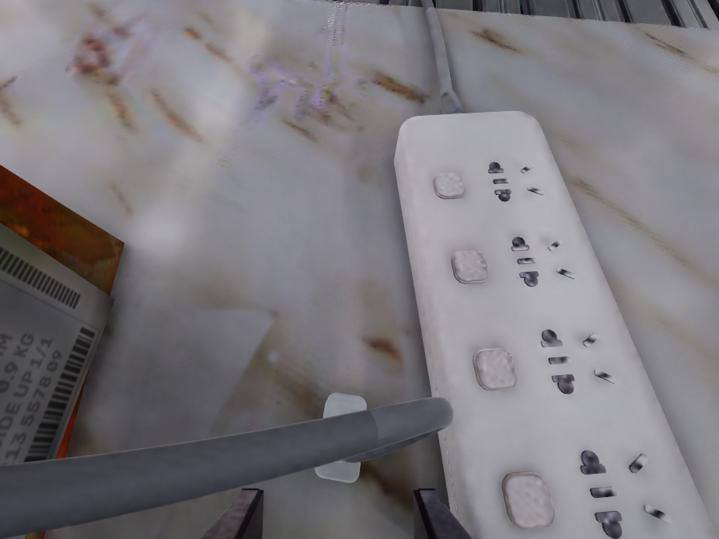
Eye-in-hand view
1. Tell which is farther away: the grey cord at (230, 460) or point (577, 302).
point (577, 302)
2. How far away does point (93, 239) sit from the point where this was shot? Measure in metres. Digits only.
0.146
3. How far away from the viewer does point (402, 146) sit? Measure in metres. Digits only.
0.163
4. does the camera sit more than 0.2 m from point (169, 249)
No.
